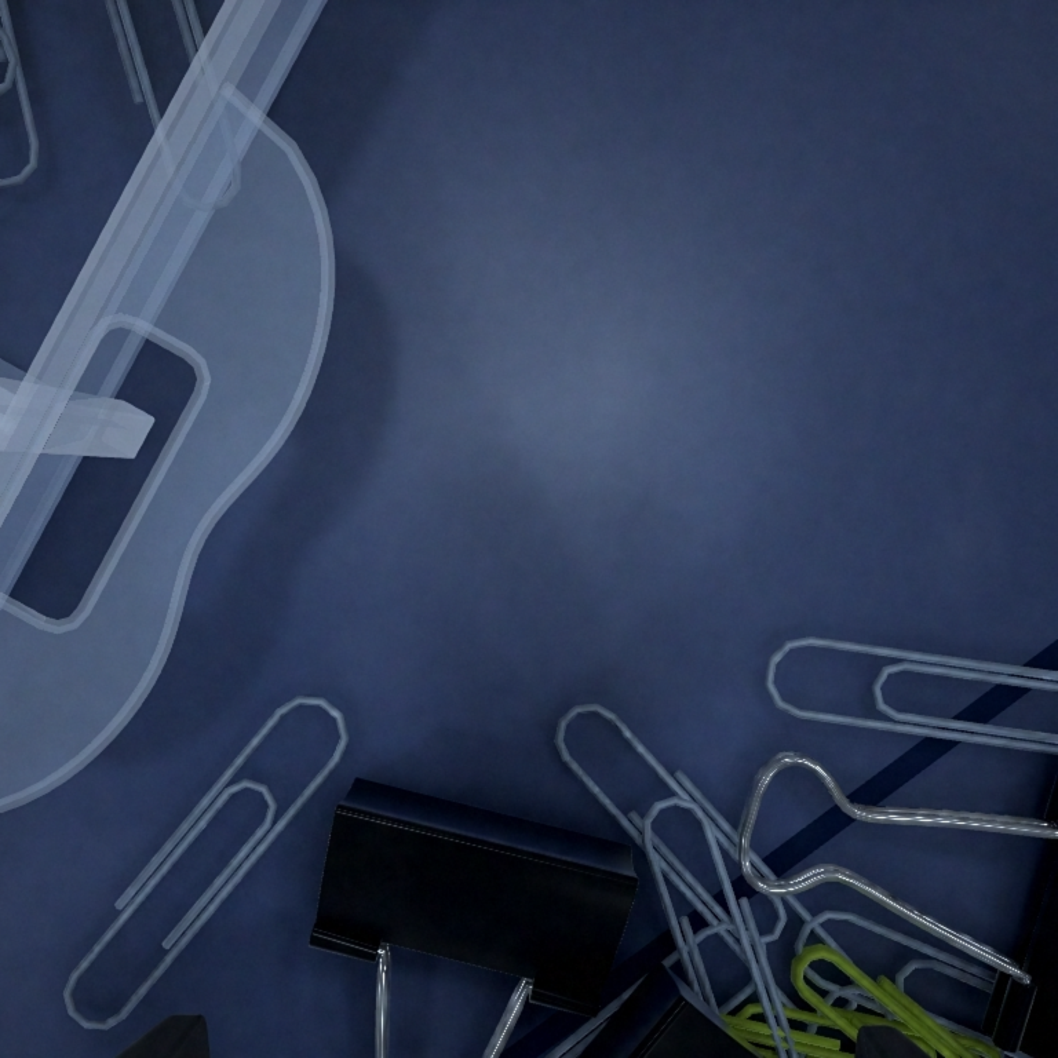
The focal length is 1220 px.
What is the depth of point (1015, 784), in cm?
13.7
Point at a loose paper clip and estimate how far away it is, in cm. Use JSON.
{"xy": [247, 783], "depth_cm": 13.7}
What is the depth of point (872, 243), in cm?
13.5
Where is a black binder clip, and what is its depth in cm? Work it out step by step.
Location: (513, 891)
Endpoints: (318, 905), (607, 977)
Size in pixels = sqrt((607 - 318)^2 + (977 - 905)^2) = 298 px
Actual size ≈ 3.2 cm
Distance = focal length * actual size / size in pixels = 1220 * 3.2 / 298 = 13.1 cm
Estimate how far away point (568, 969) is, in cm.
13.0
